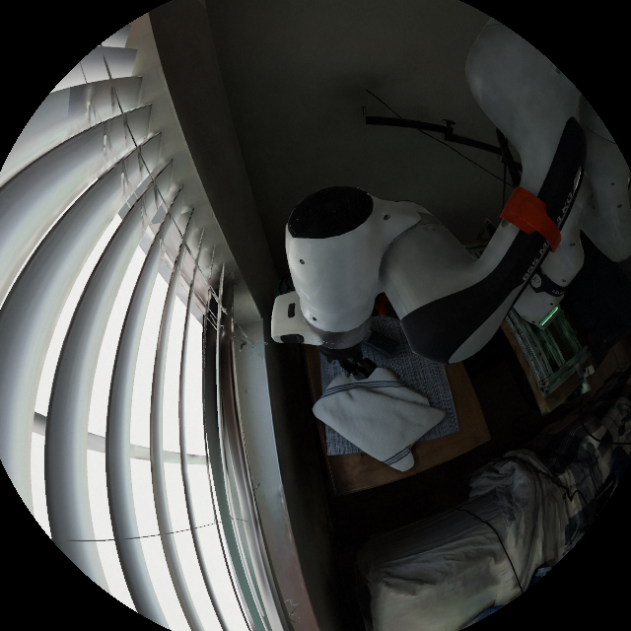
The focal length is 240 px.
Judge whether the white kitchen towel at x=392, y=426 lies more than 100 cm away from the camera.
No
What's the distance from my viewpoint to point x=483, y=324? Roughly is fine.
15 cm
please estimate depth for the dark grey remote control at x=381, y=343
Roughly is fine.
60 cm
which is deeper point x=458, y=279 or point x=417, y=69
Point x=417, y=69
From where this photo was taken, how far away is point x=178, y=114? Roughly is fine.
19 cm
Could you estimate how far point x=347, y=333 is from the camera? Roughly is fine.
26 cm
